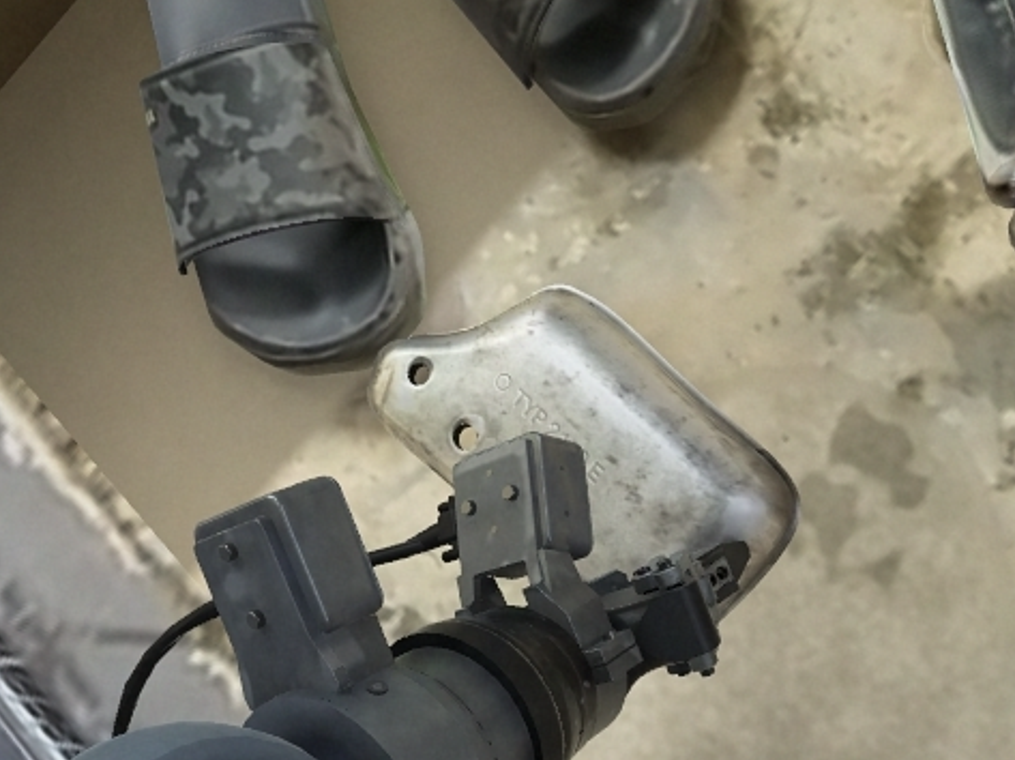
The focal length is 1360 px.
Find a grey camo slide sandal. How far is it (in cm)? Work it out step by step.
Pixel: (305, 284)
Endpoints: (156, 169), (368, 124)
Size in the image = √((368 - 156)² + (169 - 124)²) = 217 px
Physical size ≈ 10.3 cm
Distance from the camera = focal length × physical size / size in the image = 1360 × 10.3 / 217 = 64.6 cm
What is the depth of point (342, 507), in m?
0.380
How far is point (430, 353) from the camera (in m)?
0.611
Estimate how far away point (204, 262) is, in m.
0.666
